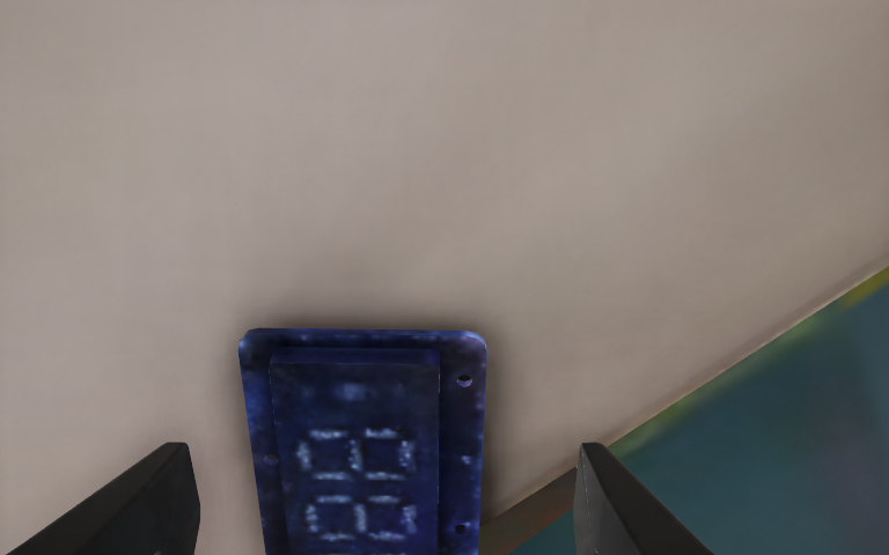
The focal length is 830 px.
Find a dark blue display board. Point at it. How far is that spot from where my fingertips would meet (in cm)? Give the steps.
Where the fingertips would meet: at (385, 476), depth ≈ 11.7 cm
Dark blue display board: at (402, 457), depth ≈ 11.4 cm
Forward = object depth - fingertip depth = 11.4 - 11.7 = -0.3 cm
Right of the fingertips ≈ 0.2 cm
Down from the fingertips ≈ -0.3 cm
Total distance = sqrt(forward^2 + right^2 + down^2) = sqrt((-0.3)^2 + 0.2^2 + (-0.3)^2) = 0.5 cm
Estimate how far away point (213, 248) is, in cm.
10.9
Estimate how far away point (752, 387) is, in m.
1.03
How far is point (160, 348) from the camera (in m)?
0.12
